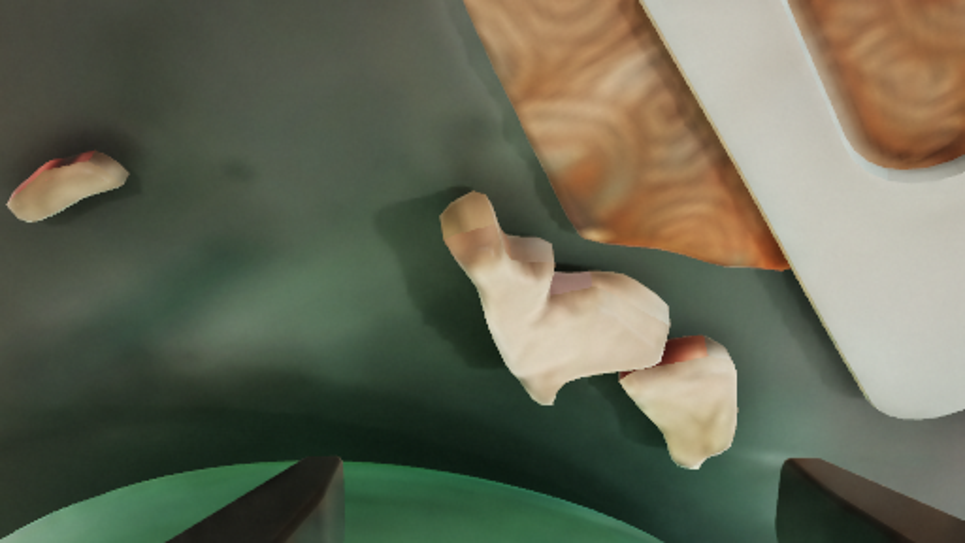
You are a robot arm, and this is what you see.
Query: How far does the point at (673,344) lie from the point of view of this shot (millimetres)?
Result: 187 millimetres, roughly.
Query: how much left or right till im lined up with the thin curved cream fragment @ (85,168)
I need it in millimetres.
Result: 74 millimetres to the left, roughly.
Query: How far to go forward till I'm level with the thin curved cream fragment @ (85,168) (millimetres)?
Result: 54 millimetres from the fingertips.
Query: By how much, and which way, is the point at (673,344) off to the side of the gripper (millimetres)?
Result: My estimate is 30 millimetres to the right.
